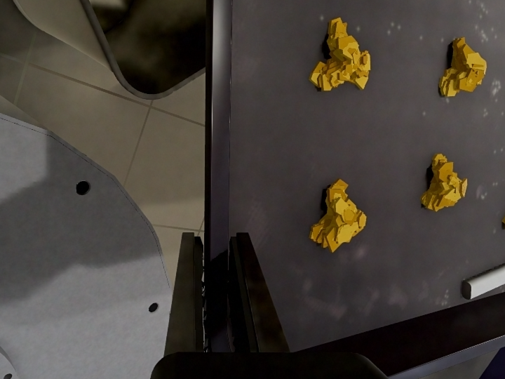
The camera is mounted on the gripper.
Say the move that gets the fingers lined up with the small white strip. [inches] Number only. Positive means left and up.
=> [-5.4, -2.1]
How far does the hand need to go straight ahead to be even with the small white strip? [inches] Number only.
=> 2.2
